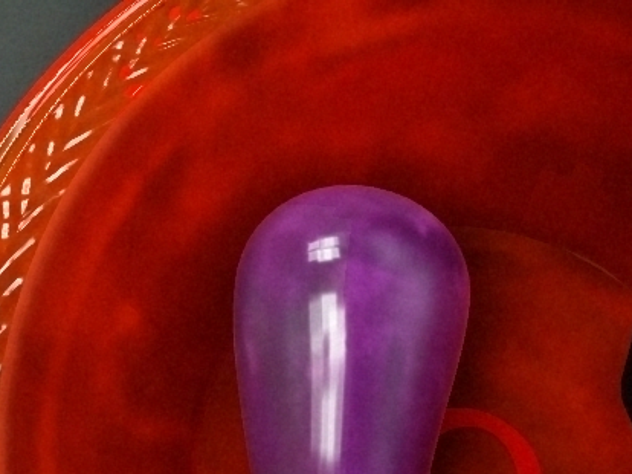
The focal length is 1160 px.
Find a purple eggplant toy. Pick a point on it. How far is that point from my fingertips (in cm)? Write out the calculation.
Where the fingertips would meet: at (305, 322), depth: about 8.2 cm
Purple eggplant toy: at (327, 295), depth: about 17.4 cm
Ahead = object depth - fingertip depth = 17.4 - 8.2 = 9.2 cm
Right of the fingertips: about 1.1 cm
Down from the fingertips: about 0.0 cm
Total distance = sqrt(ahead^2 + right^2 + down^2) = sqrt(9.2^2 + 1.1^2 + 0.0^2) = 9.3 cm
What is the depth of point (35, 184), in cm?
16.6
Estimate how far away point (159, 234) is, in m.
0.189
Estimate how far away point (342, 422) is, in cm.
17.3
